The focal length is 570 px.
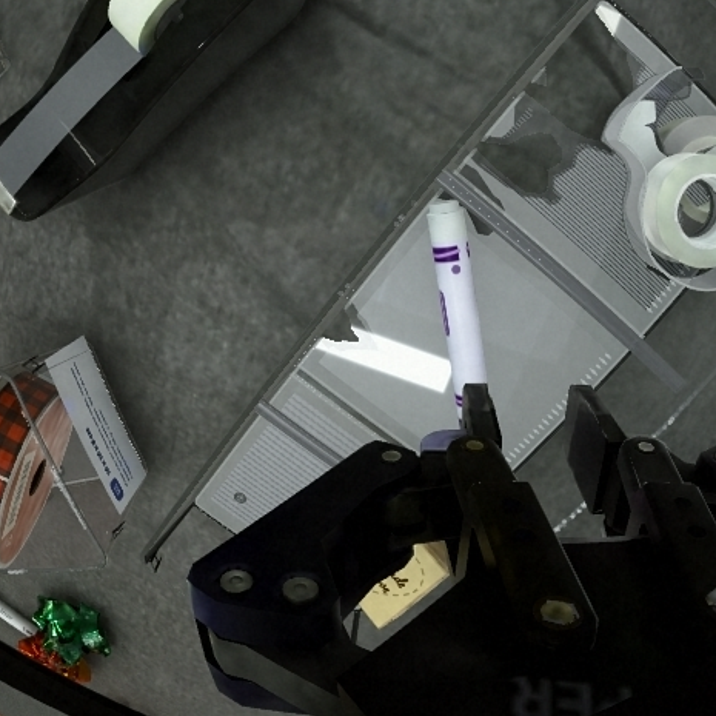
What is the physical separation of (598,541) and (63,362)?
23.6 cm

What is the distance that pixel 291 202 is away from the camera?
0.242 meters

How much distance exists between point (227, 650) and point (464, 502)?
51 mm

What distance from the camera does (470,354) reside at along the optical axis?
23.4 cm

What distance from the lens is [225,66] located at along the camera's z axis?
20.8 cm

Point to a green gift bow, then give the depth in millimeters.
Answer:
(83, 629), 339 millimeters

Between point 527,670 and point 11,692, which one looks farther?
point 11,692

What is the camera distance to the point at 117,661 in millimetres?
380

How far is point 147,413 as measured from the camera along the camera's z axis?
11.44 inches

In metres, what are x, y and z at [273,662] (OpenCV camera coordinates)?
(-0.013, 0.045, 0.076)

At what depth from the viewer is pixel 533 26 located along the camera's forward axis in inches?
7.77

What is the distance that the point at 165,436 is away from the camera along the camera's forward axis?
0.294 metres

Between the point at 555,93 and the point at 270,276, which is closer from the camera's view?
the point at 555,93

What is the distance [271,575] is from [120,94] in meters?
0.183

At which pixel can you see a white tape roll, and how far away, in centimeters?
(713, 270), 20.1 centimeters

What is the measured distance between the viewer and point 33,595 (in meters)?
0.367

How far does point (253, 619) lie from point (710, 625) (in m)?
0.064

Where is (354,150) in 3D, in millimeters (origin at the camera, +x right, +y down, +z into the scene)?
(-2, -87, 230)

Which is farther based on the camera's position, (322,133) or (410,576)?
(410,576)
